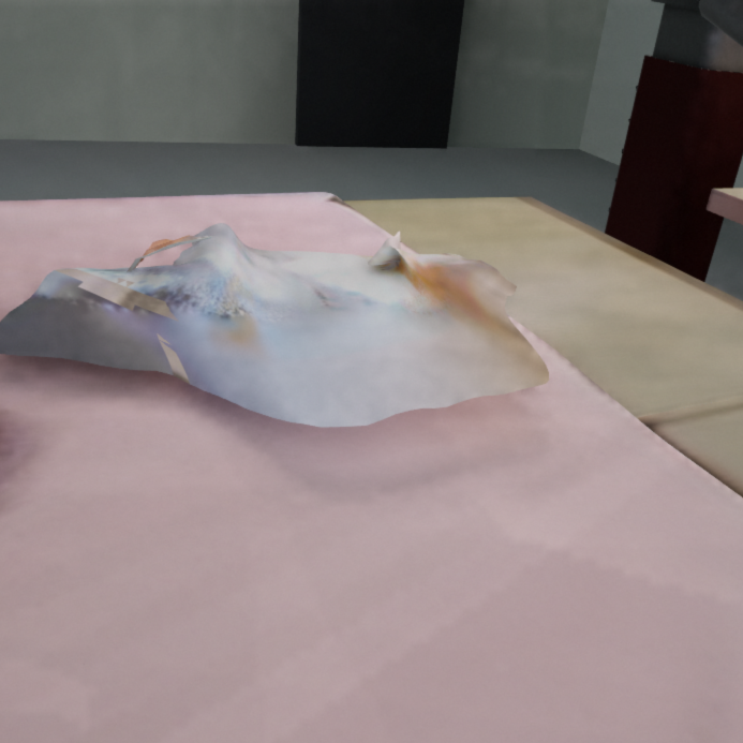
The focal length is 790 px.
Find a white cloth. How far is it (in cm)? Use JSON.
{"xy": [456, 329], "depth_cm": 41.5}
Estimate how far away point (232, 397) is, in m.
0.346
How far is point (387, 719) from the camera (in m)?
0.221
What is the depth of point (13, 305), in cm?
42.4
